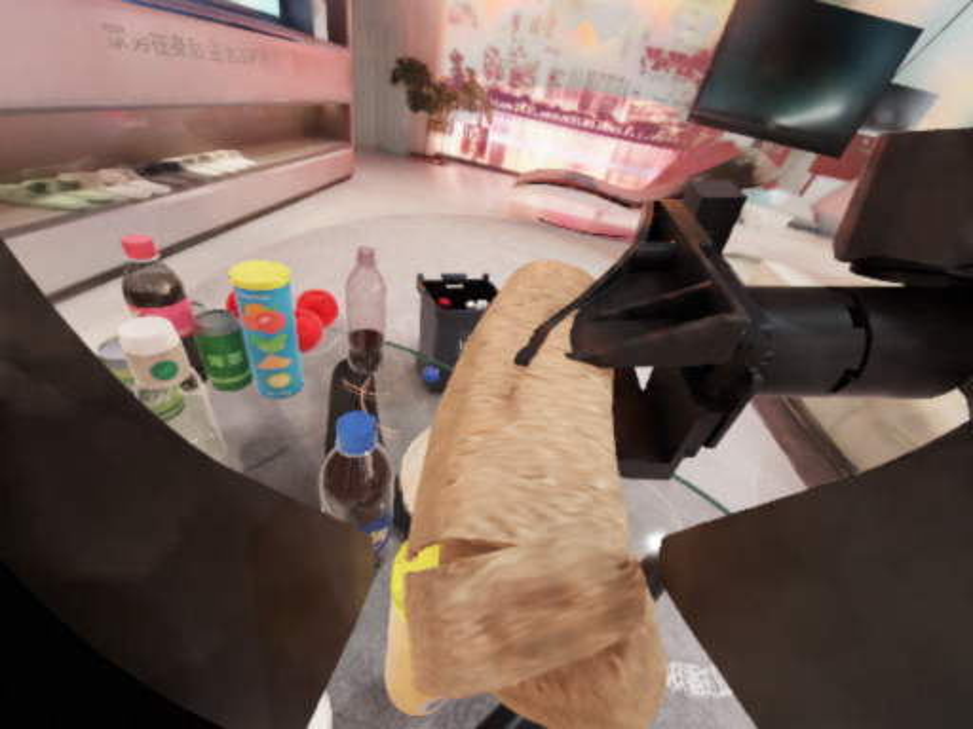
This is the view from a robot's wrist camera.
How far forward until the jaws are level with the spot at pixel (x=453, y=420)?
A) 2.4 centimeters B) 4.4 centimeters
B
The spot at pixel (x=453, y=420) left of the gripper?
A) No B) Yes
B
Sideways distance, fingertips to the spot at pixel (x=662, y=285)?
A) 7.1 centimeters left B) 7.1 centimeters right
B
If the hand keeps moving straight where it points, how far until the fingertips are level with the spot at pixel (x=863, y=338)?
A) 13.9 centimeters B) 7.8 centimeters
B
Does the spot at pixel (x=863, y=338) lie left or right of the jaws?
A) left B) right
B
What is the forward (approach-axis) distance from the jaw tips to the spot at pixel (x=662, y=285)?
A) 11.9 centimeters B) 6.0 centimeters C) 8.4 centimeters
C
